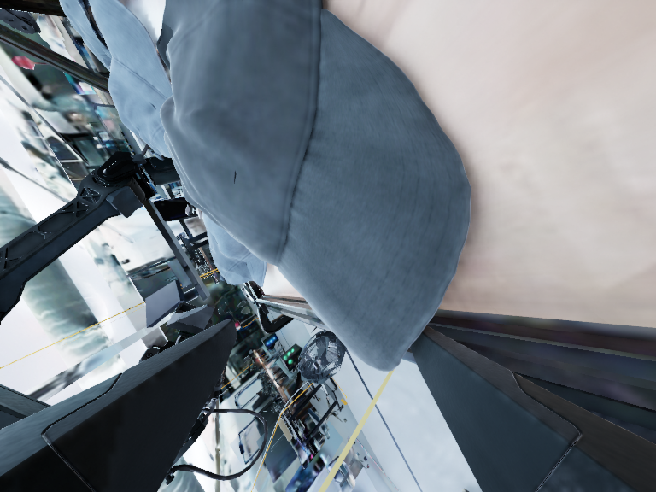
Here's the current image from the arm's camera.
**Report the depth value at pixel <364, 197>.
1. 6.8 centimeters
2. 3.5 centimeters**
1. 6.8 centimeters

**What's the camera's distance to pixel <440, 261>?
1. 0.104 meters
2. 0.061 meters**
2. 0.061 meters

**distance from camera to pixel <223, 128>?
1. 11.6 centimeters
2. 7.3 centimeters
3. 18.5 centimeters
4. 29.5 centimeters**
2. 7.3 centimeters

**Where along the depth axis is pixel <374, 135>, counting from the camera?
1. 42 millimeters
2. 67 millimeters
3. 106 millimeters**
2. 67 millimeters

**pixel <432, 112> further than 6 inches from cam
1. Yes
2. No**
2. No

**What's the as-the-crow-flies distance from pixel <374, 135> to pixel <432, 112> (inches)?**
0.8 inches

